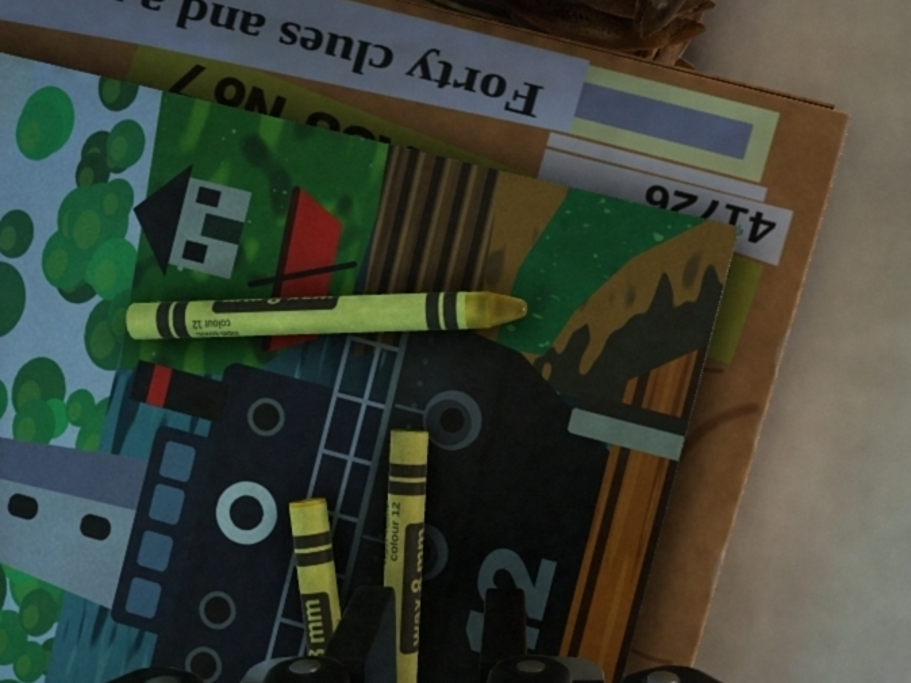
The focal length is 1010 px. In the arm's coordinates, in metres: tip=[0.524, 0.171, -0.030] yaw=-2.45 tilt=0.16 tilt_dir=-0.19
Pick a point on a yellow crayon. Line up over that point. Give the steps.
Yellow crayon: at (188, 319)
Spot straight below the gripper: (469, 601)
Offset right in the picture ≈ -0.062 m
Offset up in the picture ≈ 0.062 m
Picture right, in the arm's axes = (cos(yaw), sin(yaw)) = (cos(-2.45), sin(-2.45)) = (-0.770, -0.638)
Picture up, in the arm's axes = (-sin(yaw), cos(yaw)) = (0.638, -0.770)
Move = offset right × picture right + offset up × picture up = -0.062 × (-0.770, -0.638) + 0.062 × (0.638, -0.770) = (0.087, -0.008) m
Goal = tip + move = (0.524, 0.171) + (0.087, -0.008) = (0.611, 0.163) m
Length of the move = √(0.087² + (-0.008)²) = 0.087 m
Lined up before the move (within 0.02 m)? 0.087 ≥ 0.02, so no
